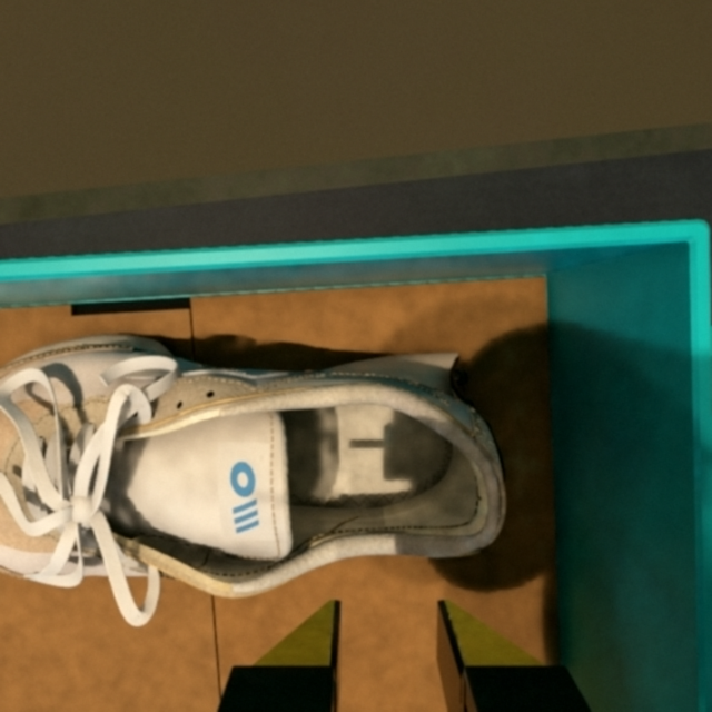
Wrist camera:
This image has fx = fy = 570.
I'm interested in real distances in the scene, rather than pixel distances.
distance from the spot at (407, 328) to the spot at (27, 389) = 19.2 centimeters
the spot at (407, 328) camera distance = 32.1 centimeters
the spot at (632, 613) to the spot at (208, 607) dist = 22.3 centimeters
